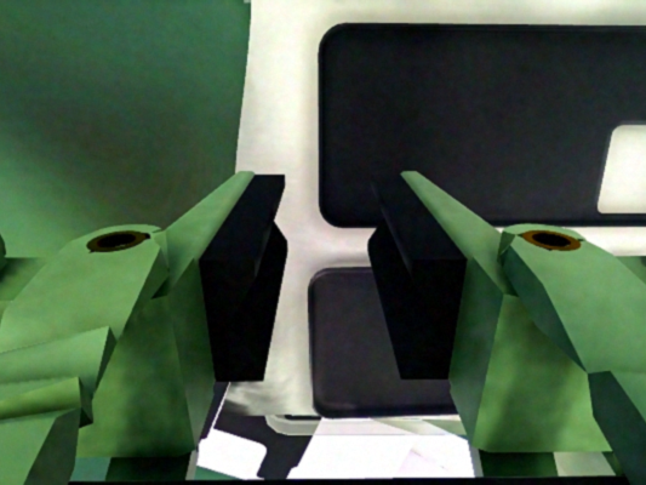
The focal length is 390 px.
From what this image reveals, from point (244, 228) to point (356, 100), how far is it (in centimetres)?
11.6

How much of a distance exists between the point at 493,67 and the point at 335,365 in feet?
0.507

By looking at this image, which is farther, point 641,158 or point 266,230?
point 641,158

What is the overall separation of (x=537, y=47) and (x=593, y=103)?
3.4 centimetres

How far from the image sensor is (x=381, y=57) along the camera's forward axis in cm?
15.7

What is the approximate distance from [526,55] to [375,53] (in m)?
0.062

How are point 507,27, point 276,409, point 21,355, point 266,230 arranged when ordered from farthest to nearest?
point 276,409 > point 507,27 > point 266,230 > point 21,355

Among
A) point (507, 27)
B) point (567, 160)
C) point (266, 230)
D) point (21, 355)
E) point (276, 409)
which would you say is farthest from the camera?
point (276, 409)

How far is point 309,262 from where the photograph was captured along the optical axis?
0.187 meters

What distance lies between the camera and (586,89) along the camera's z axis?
161 millimetres

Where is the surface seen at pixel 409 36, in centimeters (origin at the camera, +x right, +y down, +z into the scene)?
(3.4, -8.2, 15.5)

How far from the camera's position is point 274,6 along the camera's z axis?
0.150 meters

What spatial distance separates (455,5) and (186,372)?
16.7 centimetres

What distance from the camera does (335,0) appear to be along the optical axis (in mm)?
152

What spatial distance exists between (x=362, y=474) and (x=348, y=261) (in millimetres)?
184

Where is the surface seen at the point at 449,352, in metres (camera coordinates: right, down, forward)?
(0.019, 0.017, 0.060)

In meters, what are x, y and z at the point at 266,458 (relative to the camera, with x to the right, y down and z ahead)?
(-0.040, 0.152, 0.274)

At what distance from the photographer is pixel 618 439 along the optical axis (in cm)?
2.4

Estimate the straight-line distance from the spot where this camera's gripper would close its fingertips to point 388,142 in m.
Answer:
0.079

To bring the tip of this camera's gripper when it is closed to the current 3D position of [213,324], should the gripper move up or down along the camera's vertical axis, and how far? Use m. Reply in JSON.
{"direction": "down", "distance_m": 0.019}

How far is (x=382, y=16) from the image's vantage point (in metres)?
0.156

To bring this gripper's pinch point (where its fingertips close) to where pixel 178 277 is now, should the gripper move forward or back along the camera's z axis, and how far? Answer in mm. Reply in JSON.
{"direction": "back", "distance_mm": 55}

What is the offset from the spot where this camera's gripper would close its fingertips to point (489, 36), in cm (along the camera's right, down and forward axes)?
(6.5, -7.5, 5.4)

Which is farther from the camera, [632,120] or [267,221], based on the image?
[632,120]

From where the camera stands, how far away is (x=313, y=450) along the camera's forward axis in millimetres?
272

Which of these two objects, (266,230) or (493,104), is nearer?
(266,230)

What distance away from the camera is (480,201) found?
0.572 ft
